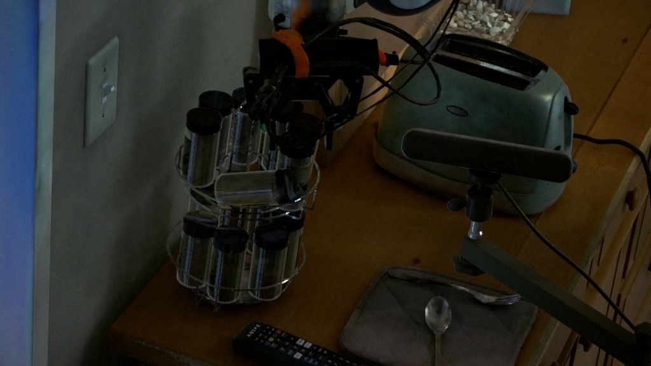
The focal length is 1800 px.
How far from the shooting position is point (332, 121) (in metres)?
2.13

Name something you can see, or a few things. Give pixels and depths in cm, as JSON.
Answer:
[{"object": "silver spoon", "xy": [437, 318], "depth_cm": 226.2}, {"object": "spice rack", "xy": [241, 301], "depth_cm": 224.6}]

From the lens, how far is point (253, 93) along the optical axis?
2102 mm

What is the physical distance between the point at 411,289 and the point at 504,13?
0.74 m

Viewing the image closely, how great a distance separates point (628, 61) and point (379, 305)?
2.695ft

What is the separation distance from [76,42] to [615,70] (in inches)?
46.32

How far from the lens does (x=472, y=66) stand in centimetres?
248.6

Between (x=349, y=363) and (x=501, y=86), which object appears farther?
(x=501, y=86)

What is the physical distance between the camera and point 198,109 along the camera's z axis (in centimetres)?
218.9

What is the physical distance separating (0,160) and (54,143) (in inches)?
2.51

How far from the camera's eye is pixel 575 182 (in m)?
2.58

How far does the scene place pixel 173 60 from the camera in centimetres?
221.3

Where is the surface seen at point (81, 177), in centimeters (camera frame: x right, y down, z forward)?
(-27.9, -0.6, 205.9)

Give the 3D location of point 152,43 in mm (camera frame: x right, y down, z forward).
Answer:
(-205, -166, 2137)

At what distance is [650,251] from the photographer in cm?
347.3

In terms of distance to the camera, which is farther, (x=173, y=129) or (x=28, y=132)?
(x=173, y=129)

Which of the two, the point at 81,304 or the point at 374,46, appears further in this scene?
the point at 81,304

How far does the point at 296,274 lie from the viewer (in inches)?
88.89
